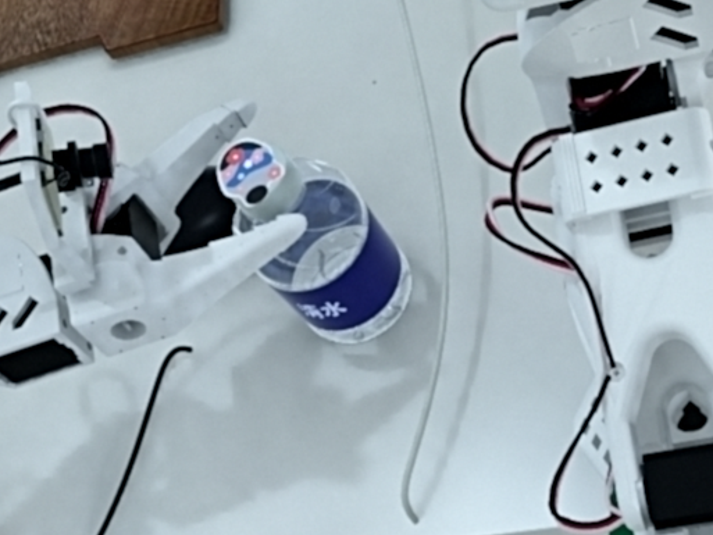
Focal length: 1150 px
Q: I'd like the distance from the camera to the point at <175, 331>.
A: Maybe 19.4 inches.
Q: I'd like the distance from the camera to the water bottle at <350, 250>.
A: Maybe 20.4 inches.
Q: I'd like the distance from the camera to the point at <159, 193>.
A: Maybe 20.4 inches.
